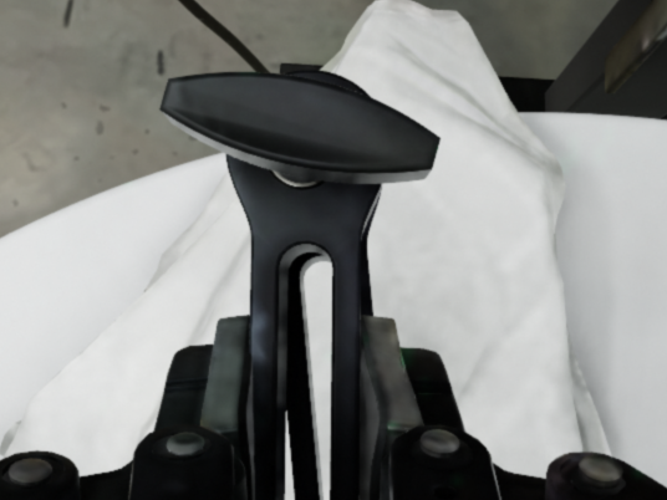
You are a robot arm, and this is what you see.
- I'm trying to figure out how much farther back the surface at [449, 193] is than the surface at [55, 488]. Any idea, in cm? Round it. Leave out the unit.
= 25
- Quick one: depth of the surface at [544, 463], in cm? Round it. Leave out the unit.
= 37
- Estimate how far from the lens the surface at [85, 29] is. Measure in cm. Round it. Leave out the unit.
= 112
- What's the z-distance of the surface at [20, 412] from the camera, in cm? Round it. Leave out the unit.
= 40
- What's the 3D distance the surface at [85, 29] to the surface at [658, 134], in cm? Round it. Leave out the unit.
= 84
